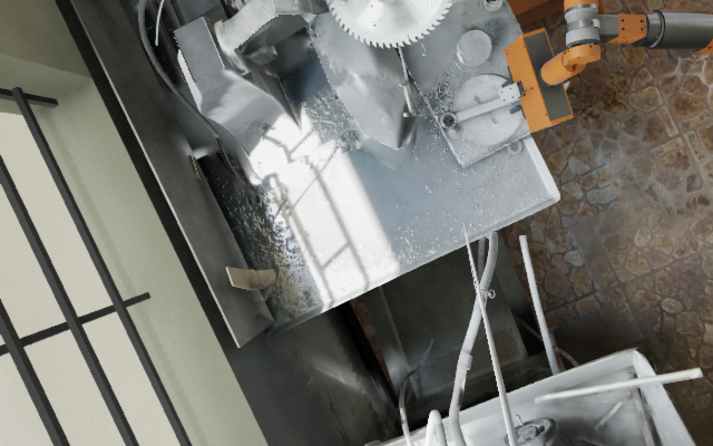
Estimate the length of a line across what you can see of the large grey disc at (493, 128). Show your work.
True size ≈ 6.5 cm
Edge pixels: (487, 111), (498, 142)
Apparent size = √((498 − 487)² + (142 − 111)²) = 33 px
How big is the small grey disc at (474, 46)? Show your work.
True size ≈ 6.8 cm
Edge pixels: (474, 30), (474, 66)
Apparent size = 66 − 30 = 36 px
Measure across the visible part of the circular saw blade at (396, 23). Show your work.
True size ≈ 16.0 cm
Edge pixels: (340, 23), (440, 23)
Apparent size = 440 − 340 = 100 px
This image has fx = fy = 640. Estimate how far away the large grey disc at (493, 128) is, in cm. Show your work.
Distance = focal length × true size ÷ apparent size = 640 × 6.5 ÷ 33 = 126.1 cm
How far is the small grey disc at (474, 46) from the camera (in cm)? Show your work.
Distance = focal length × true size ÷ apparent size = 640 × 6.8 ÷ 36 = 120.9 cm
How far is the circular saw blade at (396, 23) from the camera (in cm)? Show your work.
Distance = focal length × true size ÷ apparent size = 640 × 16.0 ÷ 100 = 102.4 cm
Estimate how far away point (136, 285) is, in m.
1.18
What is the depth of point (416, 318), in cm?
186.5
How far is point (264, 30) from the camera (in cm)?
98.6
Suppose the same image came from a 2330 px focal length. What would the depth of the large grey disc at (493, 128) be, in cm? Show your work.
Distance = focal length × true size ÷ apparent size = 2330 × 6.5 ÷ 33 = 458.9 cm
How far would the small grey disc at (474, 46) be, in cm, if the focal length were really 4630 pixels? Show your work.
Distance = focal length × true size ÷ apparent size = 4630 × 6.8 ÷ 36 = 874.6 cm
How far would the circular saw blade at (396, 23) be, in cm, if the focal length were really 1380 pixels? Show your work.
Distance = focal length × true size ÷ apparent size = 1380 × 16.0 ÷ 100 = 220.8 cm
